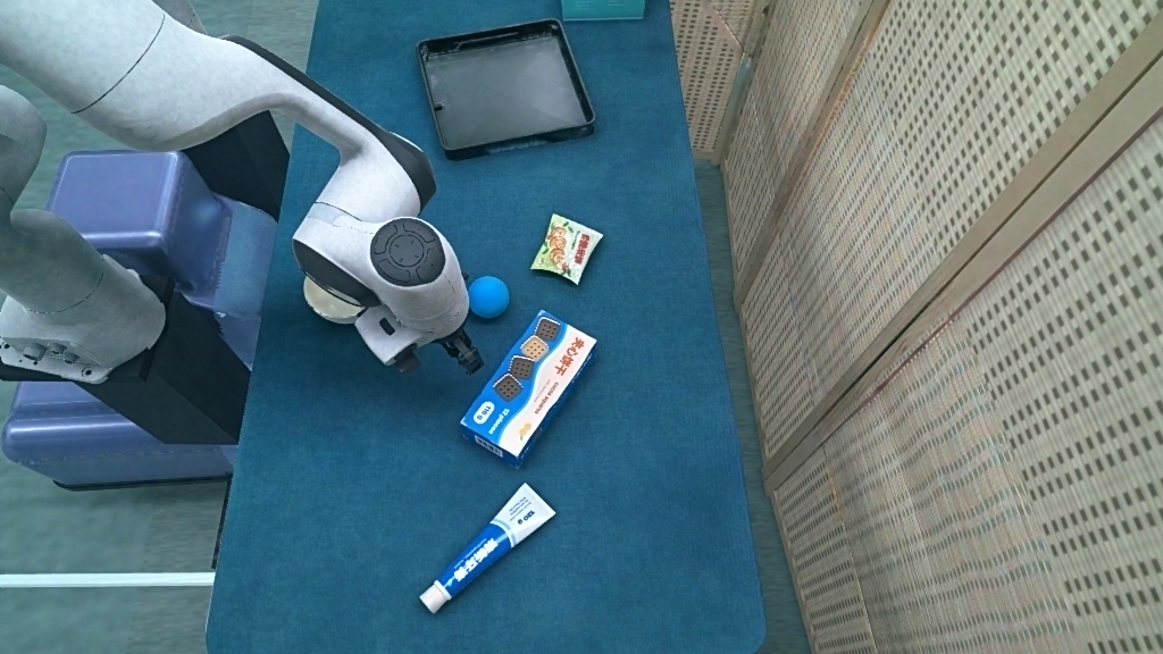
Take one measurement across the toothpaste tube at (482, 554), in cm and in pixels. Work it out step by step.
Real size ≈ 17.7 cm
Opposite edges: (443, 594), (540, 497)
Apparent size = √((540 - 443)² + (594 - 497)²) = 137 px
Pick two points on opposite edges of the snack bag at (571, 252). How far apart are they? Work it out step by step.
Real size ≈ 7.7 cm
Opposite edges: (544, 241), (588, 259)
Apparent size = √((588 - 544)² + (259 - 241)²) = 48 px
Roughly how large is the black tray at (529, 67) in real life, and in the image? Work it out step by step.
Real size ≈ 28.6 cm
Opposite edges: (429, 102), (580, 74)
Apparent size = √((580 - 429)² + (102 - 74)²) = 154 px
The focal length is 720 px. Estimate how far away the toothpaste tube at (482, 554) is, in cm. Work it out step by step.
Depth = focal length × real size / apparent size = 720 × 17.7 / 137 = 93.0 cm
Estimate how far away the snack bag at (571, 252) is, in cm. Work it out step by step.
Depth = focal length × real size / apparent size = 720 × 7.7 / 48 = 115.5 cm
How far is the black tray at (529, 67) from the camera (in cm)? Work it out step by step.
Depth = focal length × real size / apparent size = 720 × 28.6 / 154 = 133.7 cm
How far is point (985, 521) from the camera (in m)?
0.911
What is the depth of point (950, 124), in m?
0.936
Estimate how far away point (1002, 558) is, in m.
0.883
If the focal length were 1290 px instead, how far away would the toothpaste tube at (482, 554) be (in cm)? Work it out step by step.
Depth = focal length × real size / apparent size = 1290 × 17.7 / 137 = 166.7 cm
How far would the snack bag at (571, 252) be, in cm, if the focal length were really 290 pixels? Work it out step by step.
Depth = focal length × real size / apparent size = 290 × 7.7 / 48 = 46.5 cm
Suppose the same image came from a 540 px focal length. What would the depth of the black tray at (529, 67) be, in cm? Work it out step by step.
Depth = focal length × real size / apparent size = 540 × 28.6 / 154 = 100.3 cm
